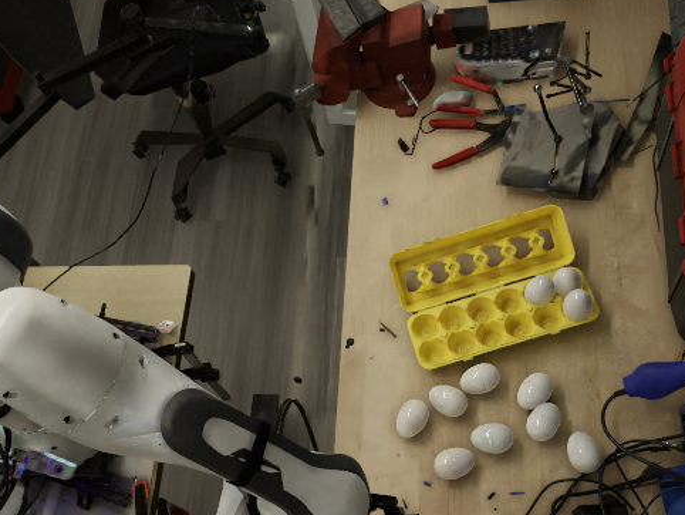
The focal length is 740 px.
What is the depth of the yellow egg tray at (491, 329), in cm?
119.3
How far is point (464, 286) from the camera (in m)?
1.256
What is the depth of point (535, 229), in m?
1.234
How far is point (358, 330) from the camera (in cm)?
126.8
